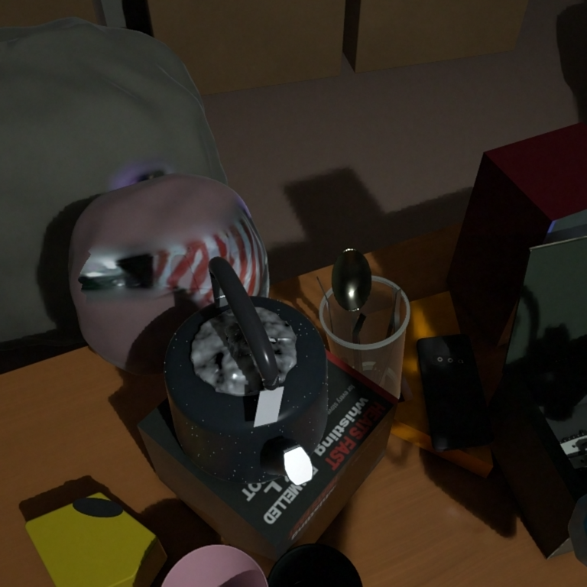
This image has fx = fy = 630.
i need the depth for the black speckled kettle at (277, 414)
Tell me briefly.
Estimated at 20.2 inches.
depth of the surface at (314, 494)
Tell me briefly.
Close to 23.6 inches.
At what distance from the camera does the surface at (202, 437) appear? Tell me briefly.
Close to 21.6 inches.
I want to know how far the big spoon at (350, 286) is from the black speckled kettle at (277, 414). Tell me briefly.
About 9.6 inches, straight-line.
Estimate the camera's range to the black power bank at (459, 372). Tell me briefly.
31.2 inches.
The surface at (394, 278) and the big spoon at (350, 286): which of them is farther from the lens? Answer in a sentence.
The surface at (394, 278) is farther.
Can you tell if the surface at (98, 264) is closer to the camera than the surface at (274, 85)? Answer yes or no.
yes
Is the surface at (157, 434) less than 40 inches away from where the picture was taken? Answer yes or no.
yes
